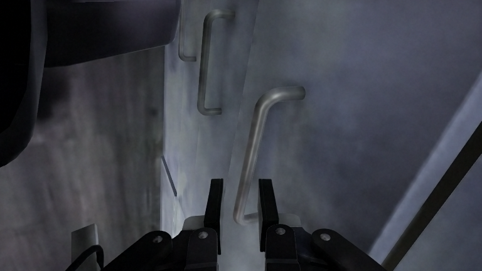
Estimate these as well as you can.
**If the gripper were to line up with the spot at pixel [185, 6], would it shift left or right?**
Left

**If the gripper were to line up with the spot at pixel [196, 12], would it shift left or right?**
Left

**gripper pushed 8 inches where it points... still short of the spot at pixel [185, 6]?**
Yep

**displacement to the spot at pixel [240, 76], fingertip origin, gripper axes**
Left: 0.0 inches, up: 1.3 inches and forward: 5.1 inches

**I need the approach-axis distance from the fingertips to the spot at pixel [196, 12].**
About 11.6 inches

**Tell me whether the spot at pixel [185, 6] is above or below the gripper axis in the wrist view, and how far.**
Up: 3.4 inches

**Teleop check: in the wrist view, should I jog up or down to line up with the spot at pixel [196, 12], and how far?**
Up: 3.1 inches

